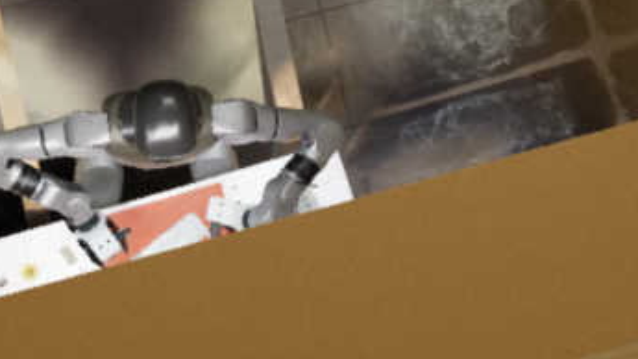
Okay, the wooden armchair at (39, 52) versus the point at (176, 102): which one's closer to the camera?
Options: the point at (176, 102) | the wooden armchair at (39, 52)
the point at (176, 102)
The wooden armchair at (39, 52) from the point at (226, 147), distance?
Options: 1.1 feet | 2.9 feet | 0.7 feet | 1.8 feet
1.8 feet
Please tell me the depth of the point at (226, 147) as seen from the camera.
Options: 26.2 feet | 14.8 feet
14.8 feet
